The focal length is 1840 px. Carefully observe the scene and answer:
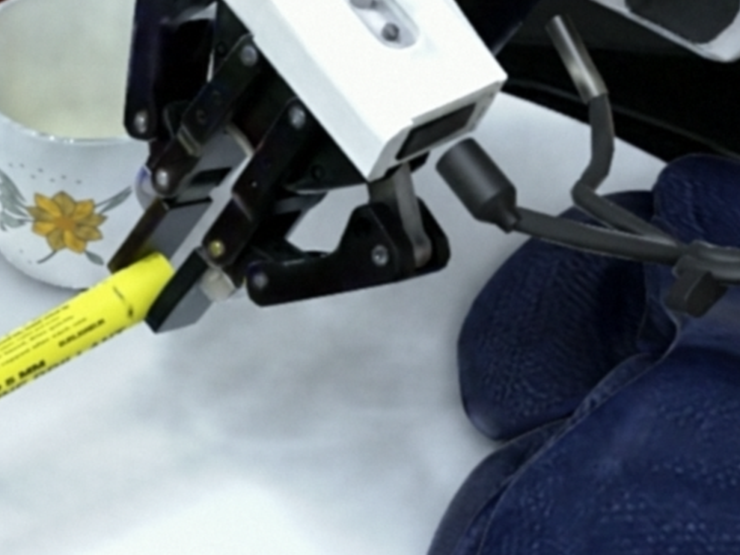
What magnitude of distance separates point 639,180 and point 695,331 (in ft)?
0.531

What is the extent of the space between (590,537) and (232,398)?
153 millimetres

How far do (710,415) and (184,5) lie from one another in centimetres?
22.6

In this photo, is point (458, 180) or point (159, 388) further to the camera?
point (159, 388)

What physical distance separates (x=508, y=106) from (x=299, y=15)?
1.397ft

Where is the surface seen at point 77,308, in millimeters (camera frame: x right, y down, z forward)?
(-92, 10, 577)

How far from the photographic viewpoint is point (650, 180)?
808mm

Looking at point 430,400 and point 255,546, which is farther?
point 430,400

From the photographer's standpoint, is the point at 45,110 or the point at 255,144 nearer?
the point at 255,144

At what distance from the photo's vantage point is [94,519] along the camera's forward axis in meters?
0.648

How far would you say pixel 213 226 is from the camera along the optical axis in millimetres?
558

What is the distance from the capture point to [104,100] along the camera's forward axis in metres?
0.747

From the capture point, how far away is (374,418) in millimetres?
696

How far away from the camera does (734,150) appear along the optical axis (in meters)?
1.388

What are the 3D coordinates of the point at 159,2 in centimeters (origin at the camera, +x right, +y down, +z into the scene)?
(-6.4, -8.4, 55.7)

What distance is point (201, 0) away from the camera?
1.813 feet

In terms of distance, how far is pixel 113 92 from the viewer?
2.441 ft
